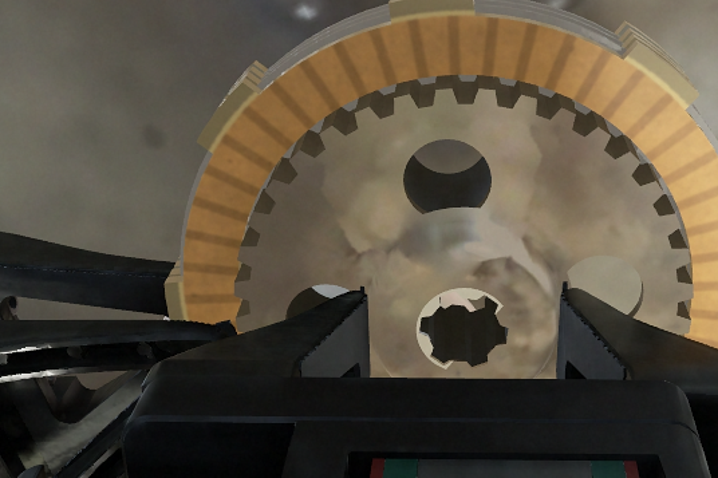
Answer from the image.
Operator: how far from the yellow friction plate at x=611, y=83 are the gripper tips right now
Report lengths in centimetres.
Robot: 5.4
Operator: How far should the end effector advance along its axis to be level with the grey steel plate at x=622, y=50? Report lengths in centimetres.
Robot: 1.4
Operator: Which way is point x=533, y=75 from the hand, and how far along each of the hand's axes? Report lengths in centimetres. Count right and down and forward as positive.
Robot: 1.3, -4.6, 1.1
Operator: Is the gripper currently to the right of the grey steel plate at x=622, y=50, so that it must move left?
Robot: no
